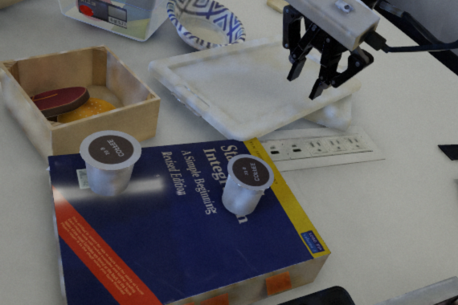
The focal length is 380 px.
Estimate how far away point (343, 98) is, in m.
0.669
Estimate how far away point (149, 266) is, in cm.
32.2
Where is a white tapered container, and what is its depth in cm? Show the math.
Position in the image: (251, 180)
Edges: (243, 215), (253, 155)
Apparent size = √((253 − 243)² + (215 − 155)²) = 61 px
Real size ≈ 6.1 cm
Distance from the camera = focal length × real size ÷ apparent size = 380 × 6.1 ÷ 61 = 38.0 cm
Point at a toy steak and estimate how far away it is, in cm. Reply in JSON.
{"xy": [59, 99], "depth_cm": 46.3}
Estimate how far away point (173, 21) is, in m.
0.652
